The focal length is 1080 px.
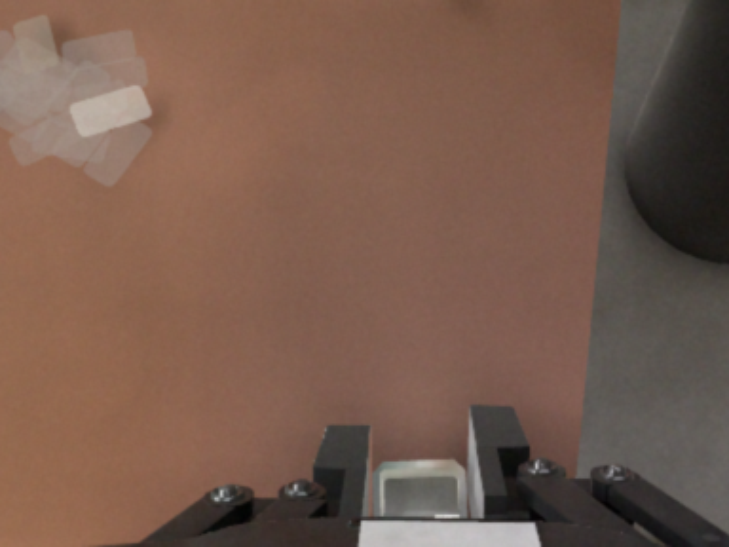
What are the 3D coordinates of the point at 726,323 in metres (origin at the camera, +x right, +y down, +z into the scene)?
(0.224, 0.031, 0.664)

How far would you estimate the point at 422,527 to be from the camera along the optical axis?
0.12 meters

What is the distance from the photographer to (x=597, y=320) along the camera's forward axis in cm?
66.8

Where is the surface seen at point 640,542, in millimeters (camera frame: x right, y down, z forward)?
(31, 30, 120)

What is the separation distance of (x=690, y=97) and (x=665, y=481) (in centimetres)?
22.9

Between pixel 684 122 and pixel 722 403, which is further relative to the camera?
pixel 722 403

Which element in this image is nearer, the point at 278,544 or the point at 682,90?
the point at 278,544

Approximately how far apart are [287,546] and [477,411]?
0.206ft

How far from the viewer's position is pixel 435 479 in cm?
18.5

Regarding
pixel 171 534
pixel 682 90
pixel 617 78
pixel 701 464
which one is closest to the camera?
pixel 171 534

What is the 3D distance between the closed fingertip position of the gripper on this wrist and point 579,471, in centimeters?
48.0

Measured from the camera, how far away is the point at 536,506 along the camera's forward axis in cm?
14.3

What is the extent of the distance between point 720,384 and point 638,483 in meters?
0.54

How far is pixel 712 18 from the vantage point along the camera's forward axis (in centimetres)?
49.9

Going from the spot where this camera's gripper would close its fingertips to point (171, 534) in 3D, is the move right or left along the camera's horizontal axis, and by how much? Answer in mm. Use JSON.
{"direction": "left", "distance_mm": 34}

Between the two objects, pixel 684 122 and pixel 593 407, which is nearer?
pixel 684 122

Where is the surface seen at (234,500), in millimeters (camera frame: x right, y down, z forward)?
(-18, 31, 149)

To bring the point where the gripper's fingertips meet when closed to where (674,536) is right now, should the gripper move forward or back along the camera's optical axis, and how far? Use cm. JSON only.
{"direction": "back", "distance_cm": 5.1}

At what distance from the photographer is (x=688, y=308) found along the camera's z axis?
66.8cm

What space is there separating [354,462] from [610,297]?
0.53m

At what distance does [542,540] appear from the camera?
0.12 m

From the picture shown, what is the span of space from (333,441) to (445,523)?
0.166 ft

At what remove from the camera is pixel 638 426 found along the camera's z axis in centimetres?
64.5

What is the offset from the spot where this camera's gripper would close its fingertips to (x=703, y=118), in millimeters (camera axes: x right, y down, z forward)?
(165, -110, 369)

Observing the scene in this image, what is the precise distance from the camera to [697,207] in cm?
62.1

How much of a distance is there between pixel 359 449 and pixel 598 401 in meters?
0.51

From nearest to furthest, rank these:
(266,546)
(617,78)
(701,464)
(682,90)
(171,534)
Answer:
(266,546)
(171,534)
(682,90)
(701,464)
(617,78)
